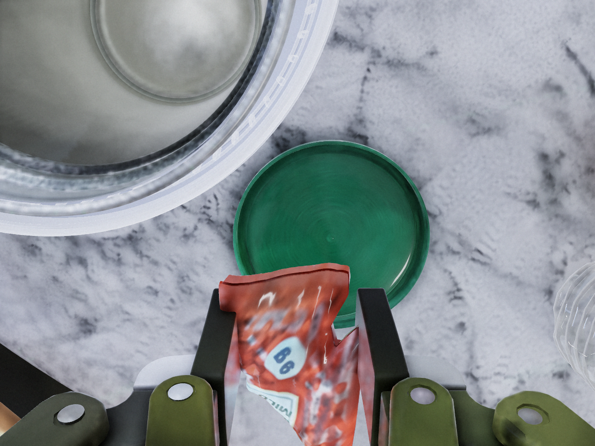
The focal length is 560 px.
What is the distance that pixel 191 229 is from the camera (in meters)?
0.254

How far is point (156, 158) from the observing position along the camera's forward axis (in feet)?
0.405

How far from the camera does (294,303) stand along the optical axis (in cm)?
13.9

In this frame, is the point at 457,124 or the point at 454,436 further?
the point at 457,124

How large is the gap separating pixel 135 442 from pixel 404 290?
174mm

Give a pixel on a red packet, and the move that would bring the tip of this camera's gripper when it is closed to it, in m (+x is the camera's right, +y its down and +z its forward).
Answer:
[291, 323], offset (-0.002, -0.001, -0.011)

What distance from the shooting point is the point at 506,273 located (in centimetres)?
25.8

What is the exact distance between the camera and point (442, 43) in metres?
0.233

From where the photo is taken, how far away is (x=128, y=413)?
10.7 cm

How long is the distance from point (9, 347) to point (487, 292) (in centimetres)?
23.0

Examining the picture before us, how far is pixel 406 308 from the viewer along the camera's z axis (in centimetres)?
26.3

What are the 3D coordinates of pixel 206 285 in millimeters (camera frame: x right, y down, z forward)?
(-43, 29, 261)

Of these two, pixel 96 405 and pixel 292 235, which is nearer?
pixel 96 405

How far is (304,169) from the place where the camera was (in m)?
0.241

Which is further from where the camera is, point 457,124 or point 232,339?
point 457,124

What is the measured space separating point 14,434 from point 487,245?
21.1cm

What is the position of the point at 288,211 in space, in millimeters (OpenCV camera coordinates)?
(-4, -5, 246)

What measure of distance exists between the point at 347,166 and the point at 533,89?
85mm
